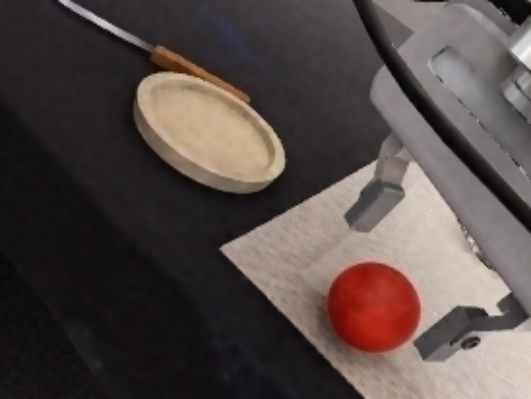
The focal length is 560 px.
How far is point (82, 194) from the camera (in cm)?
34.0
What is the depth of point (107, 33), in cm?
49.8
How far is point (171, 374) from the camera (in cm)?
32.2
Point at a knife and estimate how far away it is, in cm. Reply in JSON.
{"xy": [181, 66], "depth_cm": 49.4}
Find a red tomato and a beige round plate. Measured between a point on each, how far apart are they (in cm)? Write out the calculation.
Red tomato: pixel (363, 314), depth: about 31.2 cm
Beige round plate: pixel (190, 109), depth: about 45.1 cm
Gap across the image: about 16.6 cm
Depth gap = 45.1 - 31.2 = 13.9 cm
Total distance = sqrt(gap across the image^2 + depth gap^2) = sqrt(16.6^2 + 13.9^2) = 21.7 cm
